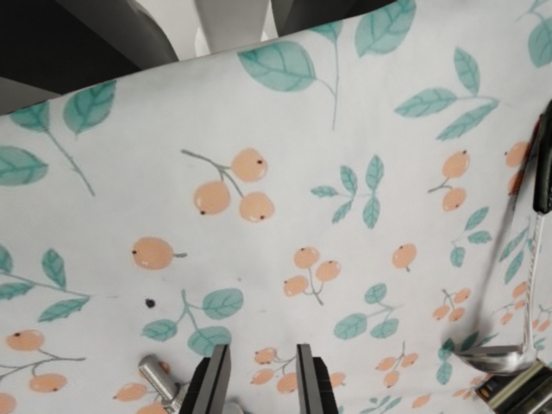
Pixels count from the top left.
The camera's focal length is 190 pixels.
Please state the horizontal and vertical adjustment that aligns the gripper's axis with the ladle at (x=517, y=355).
right 227 millimetres; down 69 millimetres

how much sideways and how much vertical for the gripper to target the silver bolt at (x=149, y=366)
left 86 millimetres; down 43 millimetres

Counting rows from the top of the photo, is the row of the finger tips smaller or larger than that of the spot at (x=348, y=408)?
smaller

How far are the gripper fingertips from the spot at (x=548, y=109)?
269 millimetres

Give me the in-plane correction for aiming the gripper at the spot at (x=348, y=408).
right 91 millimetres; down 175 millimetres

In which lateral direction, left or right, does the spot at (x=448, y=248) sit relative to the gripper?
right

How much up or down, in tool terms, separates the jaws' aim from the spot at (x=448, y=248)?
up 25 millimetres

